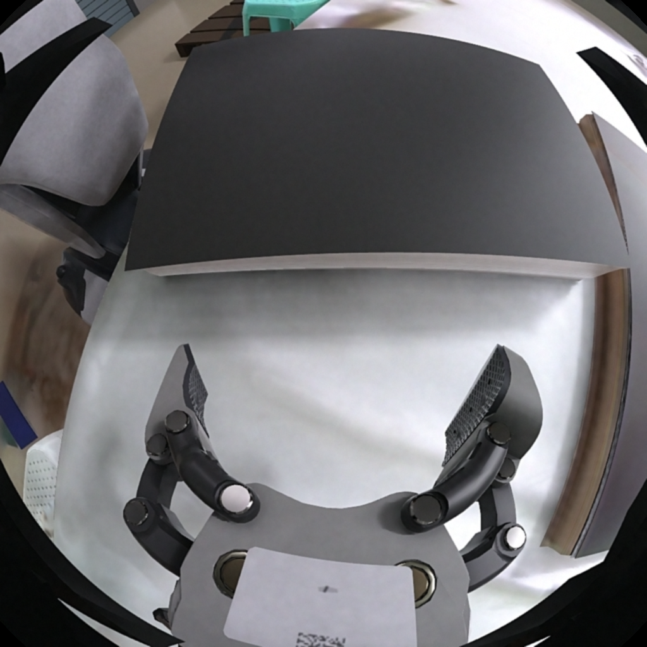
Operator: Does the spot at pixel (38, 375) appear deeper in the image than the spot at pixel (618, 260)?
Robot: Yes
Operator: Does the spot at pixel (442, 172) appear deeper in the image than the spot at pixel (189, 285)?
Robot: No
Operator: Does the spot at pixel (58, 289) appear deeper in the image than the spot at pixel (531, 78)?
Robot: Yes
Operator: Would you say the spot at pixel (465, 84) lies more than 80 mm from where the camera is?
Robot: Yes
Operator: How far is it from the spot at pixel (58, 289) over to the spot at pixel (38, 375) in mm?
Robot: 445
